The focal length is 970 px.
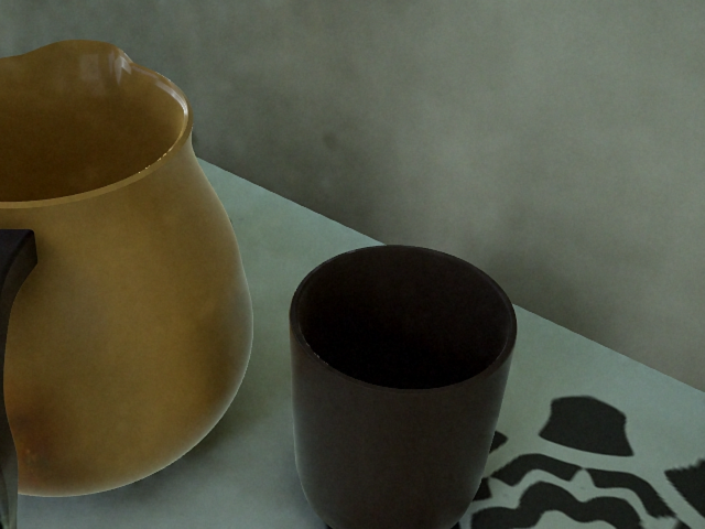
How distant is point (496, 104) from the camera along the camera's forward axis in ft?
1.292

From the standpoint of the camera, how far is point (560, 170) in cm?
39.1

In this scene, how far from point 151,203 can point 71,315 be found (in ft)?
0.134

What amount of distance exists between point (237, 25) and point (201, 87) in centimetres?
4.9

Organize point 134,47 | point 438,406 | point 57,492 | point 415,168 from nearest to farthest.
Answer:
point 438,406
point 57,492
point 415,168
point 134,47

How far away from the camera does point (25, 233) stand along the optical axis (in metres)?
0.271

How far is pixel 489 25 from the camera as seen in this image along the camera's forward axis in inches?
14.88

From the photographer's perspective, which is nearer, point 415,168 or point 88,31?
point 415,168

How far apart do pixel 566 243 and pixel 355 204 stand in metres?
0.112

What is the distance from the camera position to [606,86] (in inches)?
14.19

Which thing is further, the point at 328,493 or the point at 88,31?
the point at 88,31

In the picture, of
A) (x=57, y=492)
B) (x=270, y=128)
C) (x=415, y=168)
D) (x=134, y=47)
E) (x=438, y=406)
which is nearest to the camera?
(x=438, y=406)

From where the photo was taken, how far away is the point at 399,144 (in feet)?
1.430

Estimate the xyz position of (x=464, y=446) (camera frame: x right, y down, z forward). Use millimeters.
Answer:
(35, 57, 304)

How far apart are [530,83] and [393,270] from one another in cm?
10.0

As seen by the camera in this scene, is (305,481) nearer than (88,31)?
Yes

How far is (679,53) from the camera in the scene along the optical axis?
338 millimetres

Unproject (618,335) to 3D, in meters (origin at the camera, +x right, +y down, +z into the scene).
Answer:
(0.114, 0.030, 0.413)

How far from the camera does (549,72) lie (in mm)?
372

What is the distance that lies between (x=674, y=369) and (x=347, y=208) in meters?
0.170

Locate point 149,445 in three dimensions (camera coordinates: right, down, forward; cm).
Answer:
(-6.6, 5.9, 31.6)

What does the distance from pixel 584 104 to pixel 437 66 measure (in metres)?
0.066

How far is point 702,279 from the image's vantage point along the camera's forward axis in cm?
37.6
